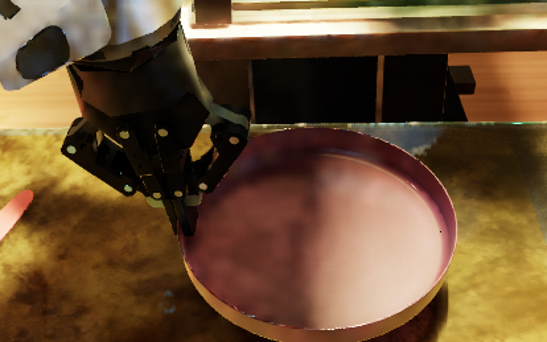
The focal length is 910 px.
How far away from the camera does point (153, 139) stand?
0.58m

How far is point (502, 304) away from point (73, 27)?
352 mm

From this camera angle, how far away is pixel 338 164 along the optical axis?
0.70 meters

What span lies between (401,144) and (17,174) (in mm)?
313

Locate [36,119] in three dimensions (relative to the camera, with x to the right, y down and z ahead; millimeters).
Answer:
(-577, -125, 2188)

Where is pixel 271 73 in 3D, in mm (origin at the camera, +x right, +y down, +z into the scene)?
(-3, -154, 1437)

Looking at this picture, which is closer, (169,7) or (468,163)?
(169,7)

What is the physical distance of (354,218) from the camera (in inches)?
25.77

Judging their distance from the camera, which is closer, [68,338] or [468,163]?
[68,338]

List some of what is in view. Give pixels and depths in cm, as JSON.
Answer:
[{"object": "coral pink knife", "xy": [12, 211], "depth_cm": 68.5}, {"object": "pink dish", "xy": [387, 225], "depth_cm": 64.9}]

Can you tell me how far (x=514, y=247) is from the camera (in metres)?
0.68

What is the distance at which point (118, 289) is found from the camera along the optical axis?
639 millimetres

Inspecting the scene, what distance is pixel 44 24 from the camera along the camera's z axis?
46.6 cm

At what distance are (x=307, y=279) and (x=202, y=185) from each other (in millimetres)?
95

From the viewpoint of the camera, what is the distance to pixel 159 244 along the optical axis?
671 mm

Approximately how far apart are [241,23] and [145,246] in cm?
34.1

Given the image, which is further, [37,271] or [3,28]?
[37,271]

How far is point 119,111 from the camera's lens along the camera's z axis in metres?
0.54
